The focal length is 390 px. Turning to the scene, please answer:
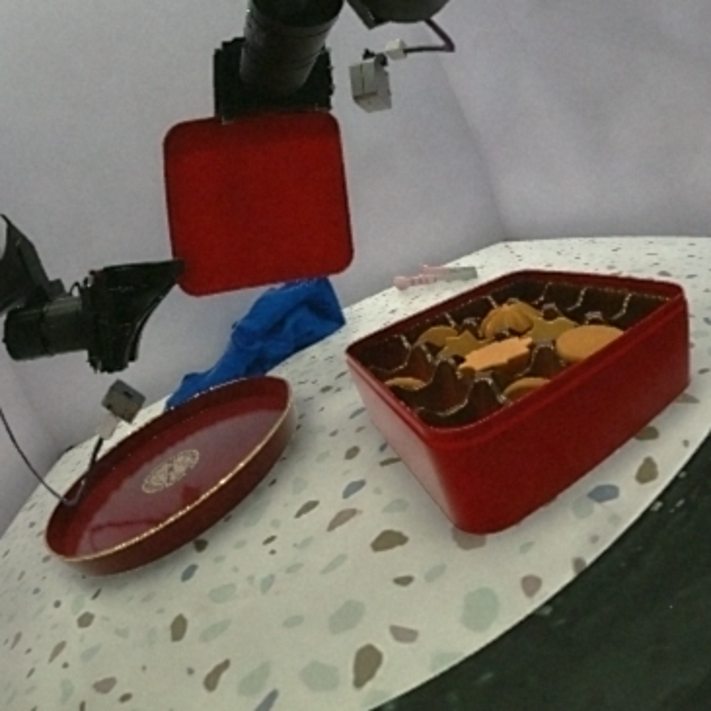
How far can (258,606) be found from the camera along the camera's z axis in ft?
0.545

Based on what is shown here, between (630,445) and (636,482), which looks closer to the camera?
(636,482)

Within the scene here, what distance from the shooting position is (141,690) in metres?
0.125

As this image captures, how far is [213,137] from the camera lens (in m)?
0.348

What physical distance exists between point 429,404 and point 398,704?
0.167 meters

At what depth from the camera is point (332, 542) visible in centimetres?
19.5

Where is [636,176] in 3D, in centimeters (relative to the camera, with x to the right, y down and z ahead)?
(48.0, -31.9, 51.1)

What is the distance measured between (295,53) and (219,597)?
329 millimetres

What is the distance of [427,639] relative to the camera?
121 mm

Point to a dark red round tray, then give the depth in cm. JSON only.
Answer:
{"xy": [184, 484], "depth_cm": 31.6}

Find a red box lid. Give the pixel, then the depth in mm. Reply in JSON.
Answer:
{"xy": [285, 193], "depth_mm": 384}

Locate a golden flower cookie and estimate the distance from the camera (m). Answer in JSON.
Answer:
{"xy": [505, 351], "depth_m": 0.210}

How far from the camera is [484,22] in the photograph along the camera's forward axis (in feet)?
1.976

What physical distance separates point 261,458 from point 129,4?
102.1 cm

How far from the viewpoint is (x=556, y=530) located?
0.470 ft

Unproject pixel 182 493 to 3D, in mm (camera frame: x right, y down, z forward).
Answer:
(-150, 116, 300)

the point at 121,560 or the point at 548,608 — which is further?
the point at 121,560

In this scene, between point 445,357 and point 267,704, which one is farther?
point 445,357

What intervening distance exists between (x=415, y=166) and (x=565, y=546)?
33.86 inches

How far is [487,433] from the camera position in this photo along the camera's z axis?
0.466 feet

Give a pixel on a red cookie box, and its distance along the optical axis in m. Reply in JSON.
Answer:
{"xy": [600, 396], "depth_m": 0.153}
